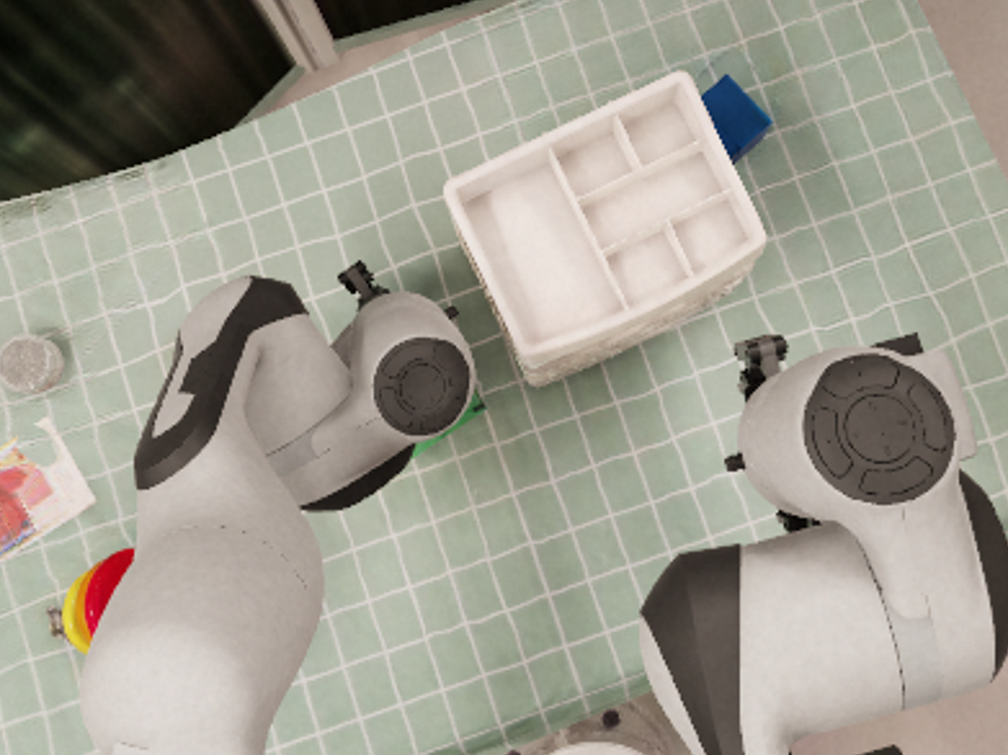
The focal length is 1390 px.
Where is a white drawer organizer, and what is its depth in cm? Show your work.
Location: (583, 271)
Edges: (483, 290), (734, 168)
Size in pixels = √((734 − 483)² + (290 − 168)²) = 279 px
True size ≈ 22.0 cm
Depth = focal length × true size / size in pixels = 1390 × 22.0 / 279 = 109.6 cm
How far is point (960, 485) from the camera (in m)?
0.677
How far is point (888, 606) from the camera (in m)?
0.654
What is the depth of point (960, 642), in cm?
65.2
